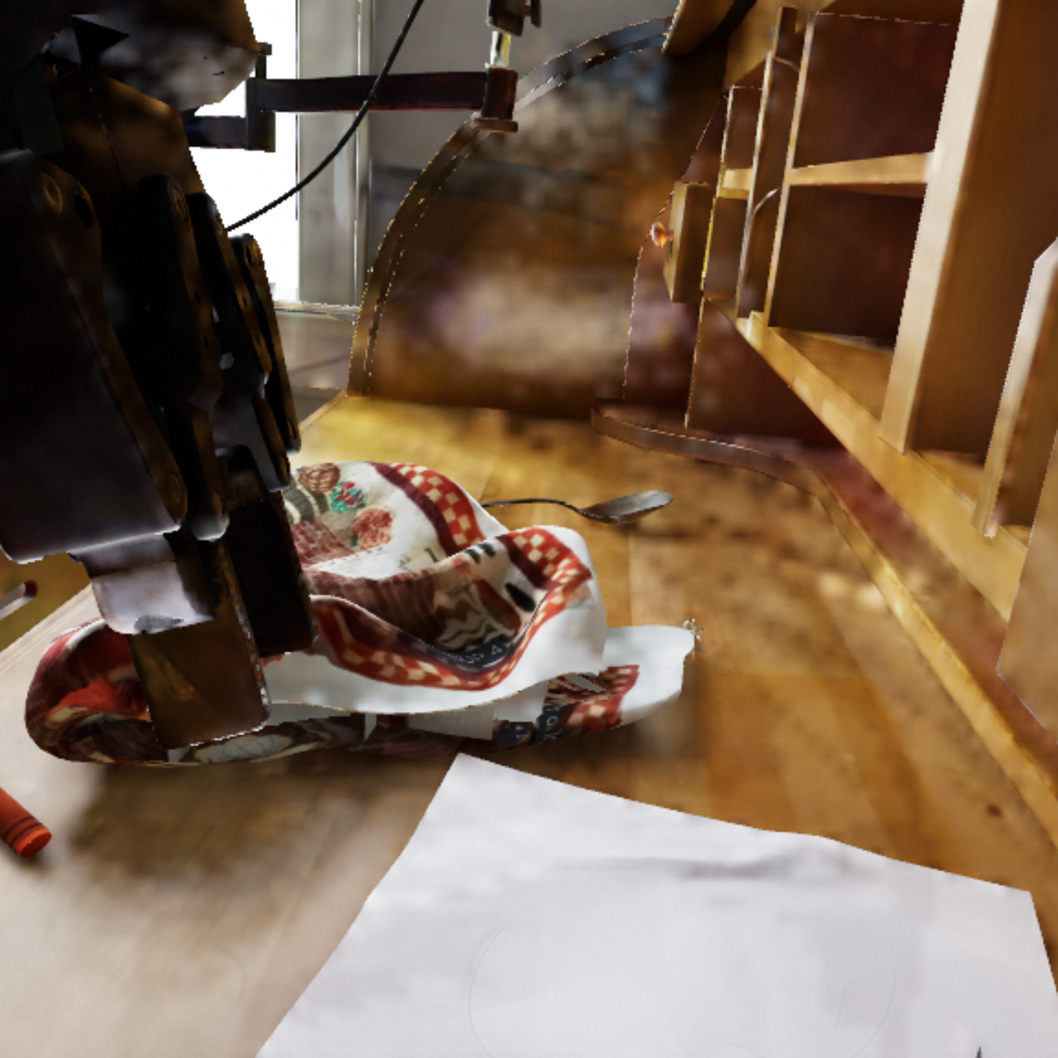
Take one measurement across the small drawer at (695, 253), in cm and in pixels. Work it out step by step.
Actual span ≈ 8.0 cm
Edges: (689, 302), (704, 183)
Span in the image = √((704 − 689)² + (302 − 183)²) = 120 px
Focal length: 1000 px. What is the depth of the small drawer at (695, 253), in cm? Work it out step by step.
Distance from the camera = focal length × actual span ÷ span in the image = 1000 × 8.0 ÷ 120 = 66.7 cm
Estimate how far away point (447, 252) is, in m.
1.01
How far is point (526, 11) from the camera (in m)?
0.68
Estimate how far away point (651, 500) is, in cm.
73.1
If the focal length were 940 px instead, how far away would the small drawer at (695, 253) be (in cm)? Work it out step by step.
Distance from the camera = focal length × actual span ÷ span in the image = 940 × 8.0 ÷ 120 = 62.7 cm
